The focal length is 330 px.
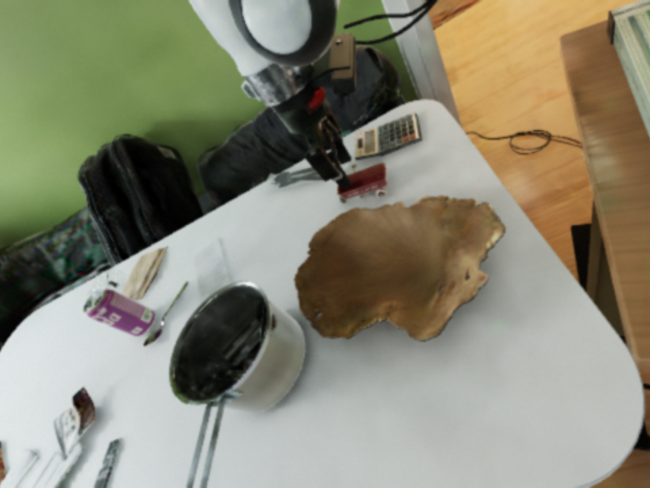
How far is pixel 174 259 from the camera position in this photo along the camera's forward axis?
0.928 meters

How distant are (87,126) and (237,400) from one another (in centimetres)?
141.3

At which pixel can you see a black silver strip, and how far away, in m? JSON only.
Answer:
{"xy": [107, 468], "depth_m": 0.600}

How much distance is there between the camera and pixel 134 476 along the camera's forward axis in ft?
1.848

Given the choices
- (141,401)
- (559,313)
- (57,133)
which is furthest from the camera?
(57,133)

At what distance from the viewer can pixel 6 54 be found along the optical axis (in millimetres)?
1218

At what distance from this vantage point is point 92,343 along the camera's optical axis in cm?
89.1

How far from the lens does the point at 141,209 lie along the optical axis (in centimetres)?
118.5

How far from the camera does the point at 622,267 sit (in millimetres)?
337

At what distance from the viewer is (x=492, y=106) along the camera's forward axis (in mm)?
1702

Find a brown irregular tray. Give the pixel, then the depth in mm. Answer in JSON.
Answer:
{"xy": [366, 282], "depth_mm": 518}

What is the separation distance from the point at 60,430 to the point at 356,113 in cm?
113.6

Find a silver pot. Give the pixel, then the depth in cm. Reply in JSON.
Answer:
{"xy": [268, 374], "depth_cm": 45.0}

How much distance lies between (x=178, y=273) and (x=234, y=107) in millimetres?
775

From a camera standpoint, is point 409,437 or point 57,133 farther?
point 57,133

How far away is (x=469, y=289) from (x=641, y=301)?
0.167 metres

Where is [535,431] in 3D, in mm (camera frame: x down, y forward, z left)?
(185, 311, -209)

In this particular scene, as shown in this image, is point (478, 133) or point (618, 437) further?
point (478, 133)

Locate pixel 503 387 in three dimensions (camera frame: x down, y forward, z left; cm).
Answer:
(15.6, 34.8, -19.6)

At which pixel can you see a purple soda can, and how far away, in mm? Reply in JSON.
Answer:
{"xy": [137, 317], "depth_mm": 764}

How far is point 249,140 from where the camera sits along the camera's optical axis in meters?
1.254
